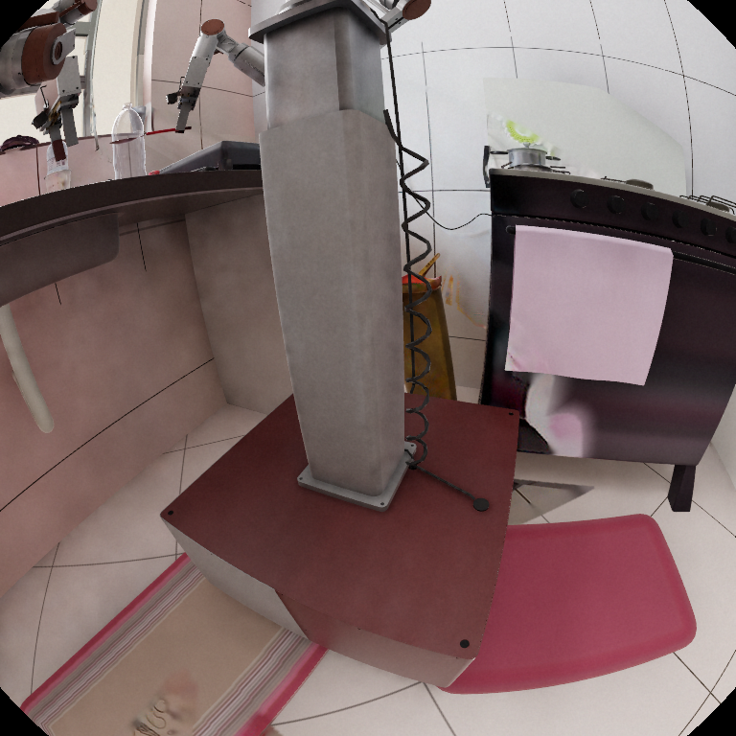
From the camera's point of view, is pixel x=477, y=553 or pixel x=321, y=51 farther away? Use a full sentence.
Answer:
Between pixel x=477, y=553 and pixel x=321, y=51, the one that lies farther from the camera is pixel x=477, y=553.
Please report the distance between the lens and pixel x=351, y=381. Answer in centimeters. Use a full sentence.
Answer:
The distance between the camera and pixel x=351, y=381 comes out to 44.6 centimetres.
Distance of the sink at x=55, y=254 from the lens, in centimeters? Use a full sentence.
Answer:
The range from the camera to the sink at x=55, y=254 is 38.9 centimetres.
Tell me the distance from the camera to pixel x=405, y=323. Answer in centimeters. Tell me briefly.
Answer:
Looking through the camera, pixel x=405, y=323 is about 106.2 centimetres away.
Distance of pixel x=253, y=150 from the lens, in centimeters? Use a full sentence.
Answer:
Relative to the camera, pixel x=253, y=150 sits at a depth of 70.5 centimetres.
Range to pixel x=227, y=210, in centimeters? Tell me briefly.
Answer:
Along the camera's viewing axis, pixel x=227, y=210 is 97.3 centimetres out.
